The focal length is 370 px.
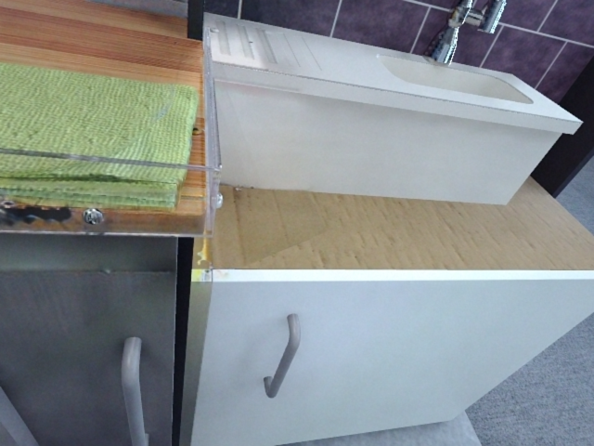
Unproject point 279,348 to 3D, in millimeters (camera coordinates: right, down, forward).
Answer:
(-17, 124, 362)

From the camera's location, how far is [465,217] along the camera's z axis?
417mm

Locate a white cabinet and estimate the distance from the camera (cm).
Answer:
(442, 360), 46.6 cm

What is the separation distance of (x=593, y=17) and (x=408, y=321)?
0.41 metres

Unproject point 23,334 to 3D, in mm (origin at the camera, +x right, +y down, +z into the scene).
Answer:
(-155, 63, 210)

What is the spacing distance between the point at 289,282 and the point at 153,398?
144 millimetres

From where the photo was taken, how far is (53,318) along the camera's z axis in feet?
0.67

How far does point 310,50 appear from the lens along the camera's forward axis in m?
0.34

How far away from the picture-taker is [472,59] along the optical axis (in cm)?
43.7

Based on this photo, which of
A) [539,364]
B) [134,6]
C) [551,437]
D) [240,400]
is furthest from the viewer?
[539,364]

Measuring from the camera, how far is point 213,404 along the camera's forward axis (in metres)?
0.42

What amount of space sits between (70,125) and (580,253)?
1.641 ft

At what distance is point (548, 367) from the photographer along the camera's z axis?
0.86m

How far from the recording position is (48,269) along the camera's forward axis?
180mm

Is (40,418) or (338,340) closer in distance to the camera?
(40,418)

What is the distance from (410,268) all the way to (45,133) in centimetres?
28.6

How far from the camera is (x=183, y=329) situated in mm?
260

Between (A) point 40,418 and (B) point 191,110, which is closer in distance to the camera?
(B) point 191,110
